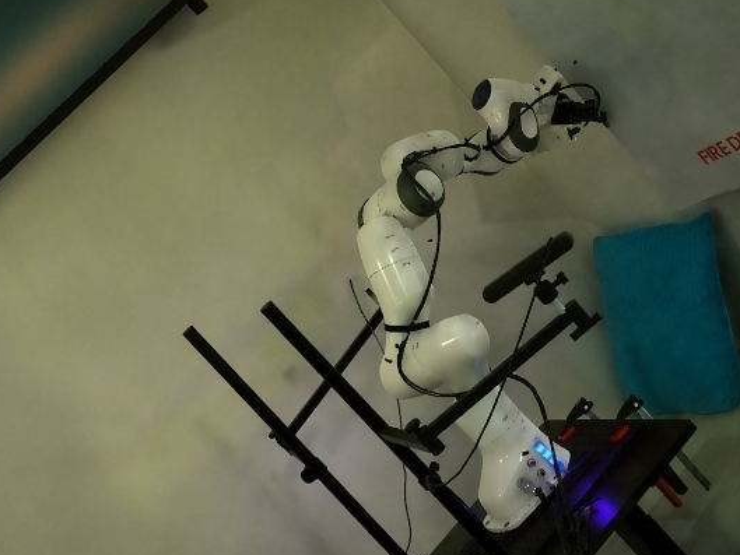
The spot at pixel (x=224, y=266) from the turquoise pillow located at (x=645, y=309), distance?
=> My estimate is 1.04 meters.
Could you estimate how far the turquoise pillow located at (x=645, y=309) is from the camera?
=> The turquoise pillow located at (x=645, y=309) sits about 4.43 meters away.
Estimate the camera's range to the spot at pixel (x=239, y=53).
=> It's 4.33 meters away.
What is the depth value of the spot at pixel (x=46, y=455)?
=> 3.94 meters or so.
Check whether the distance from the camera to the spot at pixel (x=726, y=271) exceeds 6 meters. Answer yes or no.
=> no
